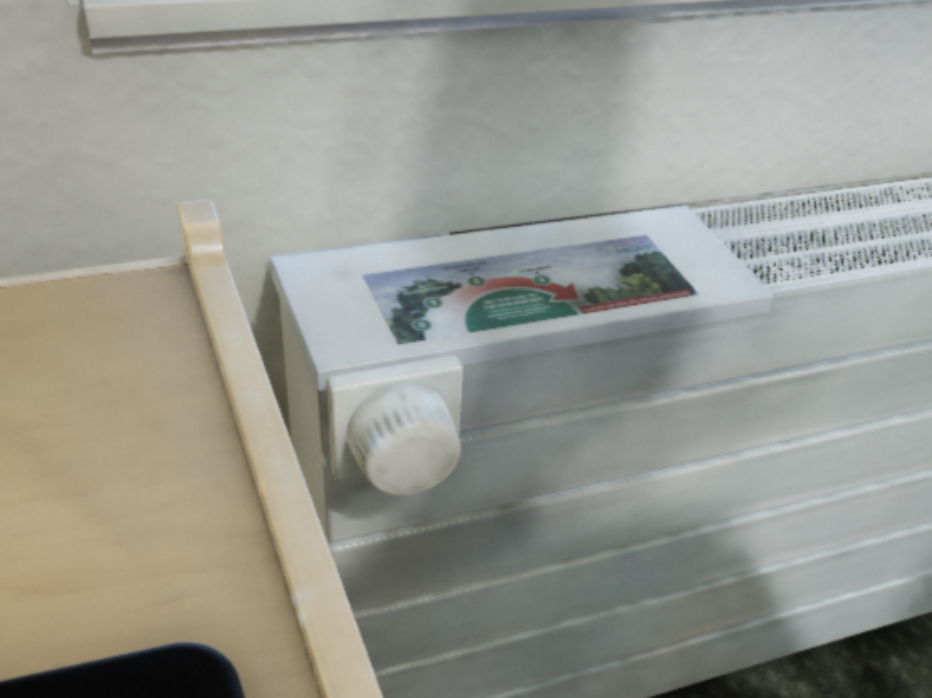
<question>Determine whether the white ridged knob at (398, 452) is narrower than 3 centimeters. Answer yes or no.</question>
<answer>No</answer>
<question>How far off is the white ridged knob at (398, 452) from whoever took this picture? Roughly is fine. Reply in plain English.</question>
<answer>Looking through the camera, the white ridged knob at (398, 452) is about 61 centimeters away.</answer>
